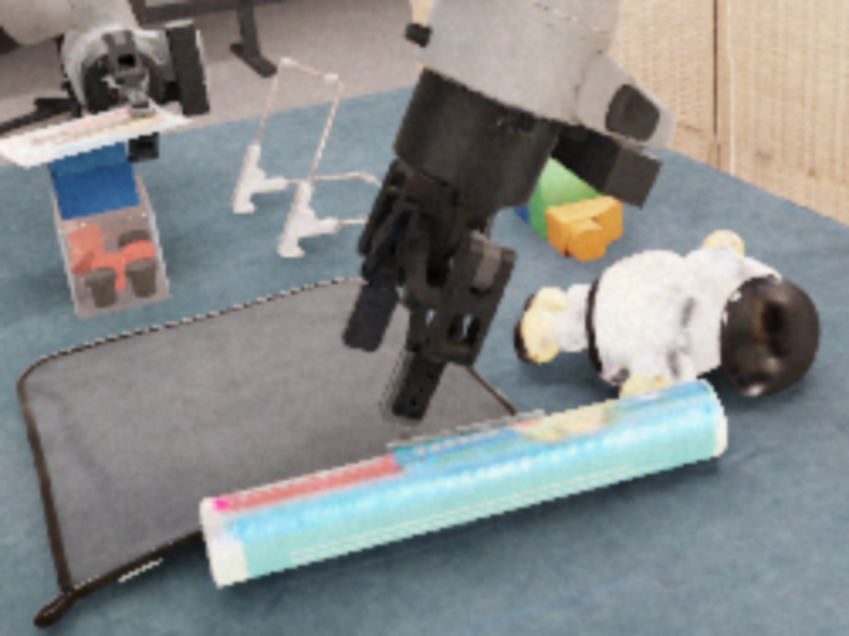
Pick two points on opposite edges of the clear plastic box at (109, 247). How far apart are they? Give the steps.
Actual span ≈ 7.4 cm
Edge pixels: (64, 258), (158, 237)
Span in the image = √((158 − 64)² + (258 − 237)²) = 96 px
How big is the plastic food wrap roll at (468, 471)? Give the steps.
Actual span ≈ 29.0 cm
Edge pixels: (206, 540), (720, 406)
Span in the image = √((720 − 206)² + (540 − 406)²) = 531 px
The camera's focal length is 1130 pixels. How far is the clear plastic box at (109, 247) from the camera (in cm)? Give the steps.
Depth = focal length × actual span ÷ span in the image = 1130 × 7.4 ÷ 96 = 87.1 cm
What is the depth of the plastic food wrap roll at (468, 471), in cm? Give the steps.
Depth = focal length × actual span ÷ span in the image = 1130 × 29.0 ÷ 531 = 61.7 cm
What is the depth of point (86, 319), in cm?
91.9
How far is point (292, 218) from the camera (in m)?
0.994
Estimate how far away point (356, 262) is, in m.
0.980
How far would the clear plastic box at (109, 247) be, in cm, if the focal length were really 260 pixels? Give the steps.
Depth = focal length × actual span ÷ span in the image = 260 × 7.4 ÷ 96 = 20.0 cm
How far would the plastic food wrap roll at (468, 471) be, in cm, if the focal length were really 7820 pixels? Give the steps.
Depth = focal length × actual span ÷ span in the image = 7820 × 29.0 ÷ 531 = 427.1 cm
